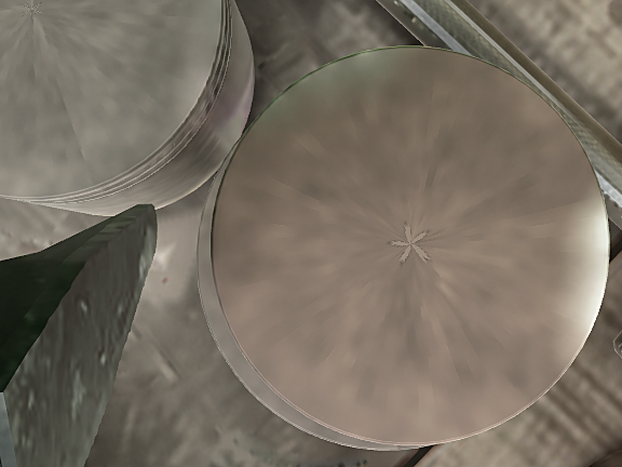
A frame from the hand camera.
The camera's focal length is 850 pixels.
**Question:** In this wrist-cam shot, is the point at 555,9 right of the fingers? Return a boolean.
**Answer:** true

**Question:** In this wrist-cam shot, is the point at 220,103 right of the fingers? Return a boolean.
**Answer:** false

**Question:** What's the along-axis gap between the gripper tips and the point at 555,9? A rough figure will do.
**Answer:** 0.11 m

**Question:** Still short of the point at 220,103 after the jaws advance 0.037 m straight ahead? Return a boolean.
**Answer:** true

